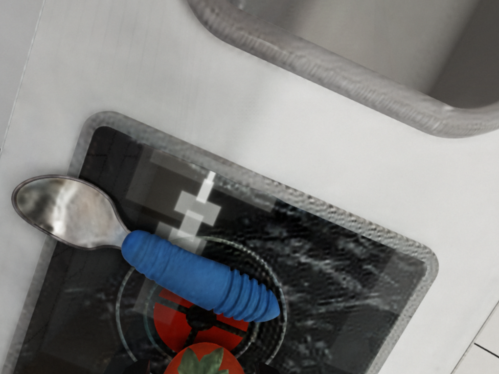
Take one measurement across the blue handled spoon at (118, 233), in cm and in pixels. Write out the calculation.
True size: about 13.3 cm
Endpoints: (19, 184), (279, 314)
Apparent size = sqrt((279 - 19)^2 + (314 - 184)^2) = 291 px
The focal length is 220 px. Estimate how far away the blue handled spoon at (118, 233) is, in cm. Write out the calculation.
Distance from the camera = focal length * true size / apparent size = 220 * 13.3 / 291 = 10.1 cm
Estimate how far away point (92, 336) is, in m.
0.118
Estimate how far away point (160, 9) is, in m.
0.099
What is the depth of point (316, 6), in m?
0.146
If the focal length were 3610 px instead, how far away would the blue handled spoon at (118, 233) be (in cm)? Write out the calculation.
Distance from the camera = focal length * true size / apparent size = 3610 * 13.3 / 291 = 165.0 cm
